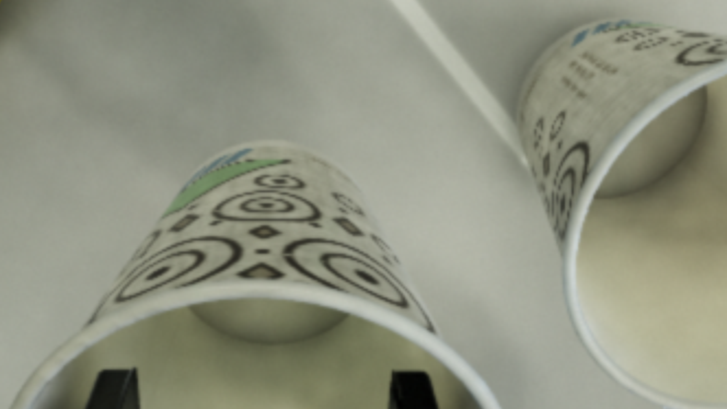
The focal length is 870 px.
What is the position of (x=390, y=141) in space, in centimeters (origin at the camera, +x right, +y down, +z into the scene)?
(0.9, -2.2, 30.3)

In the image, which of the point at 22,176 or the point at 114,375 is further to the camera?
the point at 22,176

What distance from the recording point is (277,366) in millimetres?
243

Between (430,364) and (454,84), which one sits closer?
(430,364)

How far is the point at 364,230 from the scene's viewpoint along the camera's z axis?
0.183 meters

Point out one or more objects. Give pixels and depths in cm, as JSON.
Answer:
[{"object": "coffee cup", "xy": [721, 270], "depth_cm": 25.7}]

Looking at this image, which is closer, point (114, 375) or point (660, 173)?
point (114, 375)

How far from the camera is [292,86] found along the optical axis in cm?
29.3

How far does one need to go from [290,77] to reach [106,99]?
0.063 m

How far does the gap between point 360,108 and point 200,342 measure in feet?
0.336

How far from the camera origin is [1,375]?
1.078ft

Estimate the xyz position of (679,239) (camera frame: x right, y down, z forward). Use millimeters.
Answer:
(97, 11, 275)

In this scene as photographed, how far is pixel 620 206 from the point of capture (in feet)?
0.979

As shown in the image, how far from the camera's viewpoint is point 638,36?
24.5 cm

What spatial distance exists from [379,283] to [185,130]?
0.533 ft

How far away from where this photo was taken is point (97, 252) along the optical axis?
1.022ft

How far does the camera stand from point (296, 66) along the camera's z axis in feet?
0.954

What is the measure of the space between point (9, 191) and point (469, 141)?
163 millimetres
